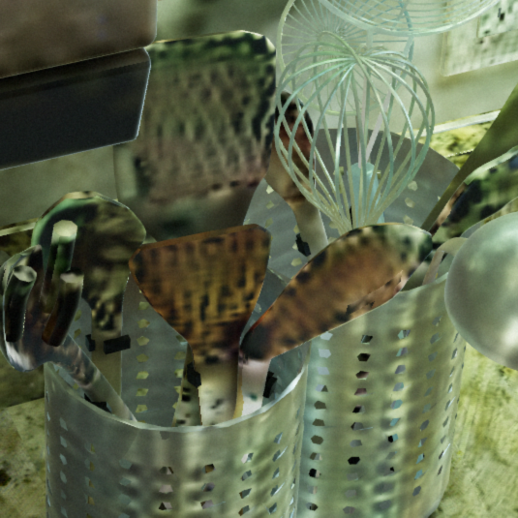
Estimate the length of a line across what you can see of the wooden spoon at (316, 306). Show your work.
Real size ≈ 10.6 cm
Opposite edges: (238, 372), (414, 226)
Apparent size = √((414 - 238)² + (372 - 226)²) = 229 px
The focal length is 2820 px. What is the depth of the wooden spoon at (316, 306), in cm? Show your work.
Distance from the camera = focal length · real size / apparent size = 2820 · 10.6 / 229 = 130.5 cm
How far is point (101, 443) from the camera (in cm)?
124.3
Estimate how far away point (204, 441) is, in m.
1.230
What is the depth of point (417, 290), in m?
1.292
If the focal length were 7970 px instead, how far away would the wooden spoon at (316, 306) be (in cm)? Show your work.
Distance from the camera = focal length · real size / apparent size = 7970 · 10.6 / 229 = 368.9 cm
